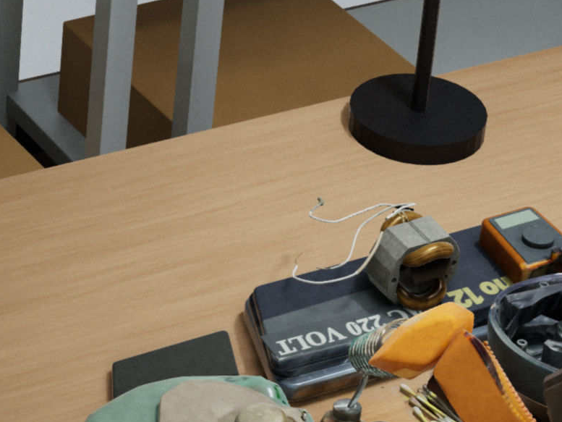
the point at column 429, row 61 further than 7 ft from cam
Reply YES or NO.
YES.

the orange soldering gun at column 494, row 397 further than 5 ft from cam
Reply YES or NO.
YES.

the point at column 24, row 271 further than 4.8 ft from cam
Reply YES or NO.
YES.

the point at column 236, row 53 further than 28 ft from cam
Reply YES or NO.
NO.

